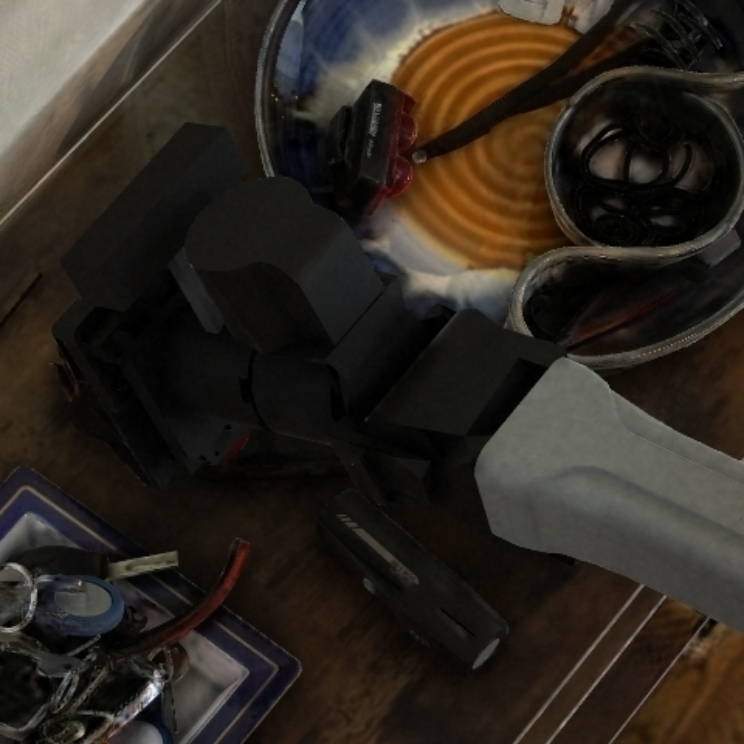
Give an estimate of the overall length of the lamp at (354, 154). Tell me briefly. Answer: 0.2 feet, roughly.
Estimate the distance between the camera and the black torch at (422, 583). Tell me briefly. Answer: Estimated at 4.7 feet.
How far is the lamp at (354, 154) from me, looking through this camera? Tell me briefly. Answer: Roughly 5.0 feet from the viewpoint.
